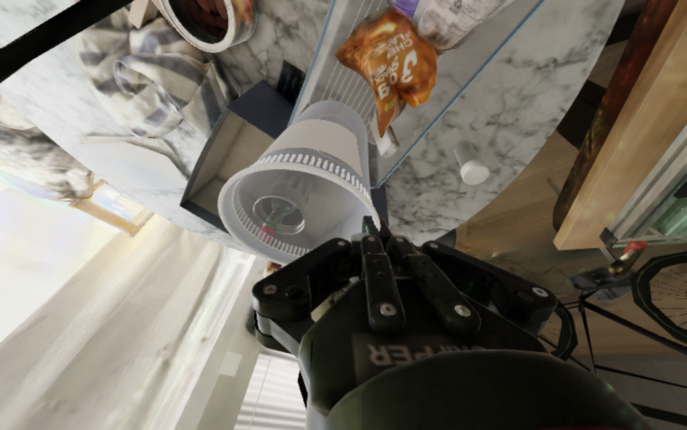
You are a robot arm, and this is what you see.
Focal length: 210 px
From fingertips to the orange snack bag at x=395, y=81, what's the distance in millimeters? Answer in a sentence.
The orange snack bag at x=395, y=81 lies roughly 193 millimetres from the fingertips.
